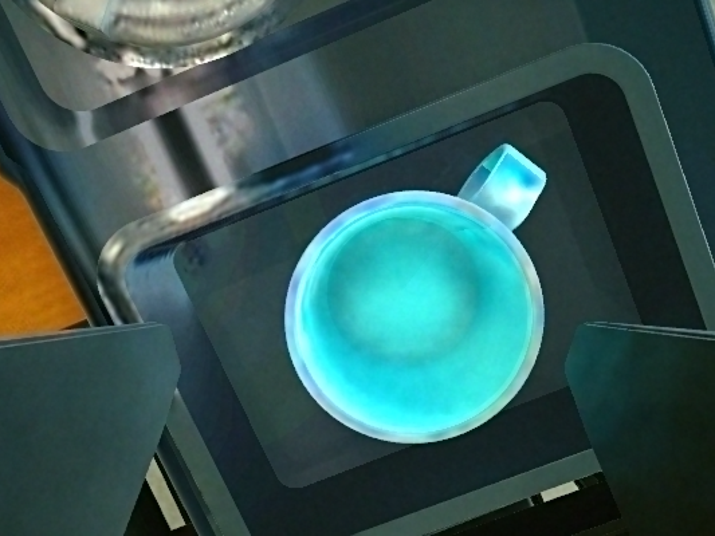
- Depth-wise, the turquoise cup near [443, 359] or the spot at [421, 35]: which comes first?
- The spot at [421, 35].
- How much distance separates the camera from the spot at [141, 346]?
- 86 millimetres.
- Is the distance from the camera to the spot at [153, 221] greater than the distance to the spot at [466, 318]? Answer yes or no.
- No.
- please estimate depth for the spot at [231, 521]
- 154 millimetres.
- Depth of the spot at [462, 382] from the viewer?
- 156 millimetres.
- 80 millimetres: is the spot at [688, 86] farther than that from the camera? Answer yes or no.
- Yes.
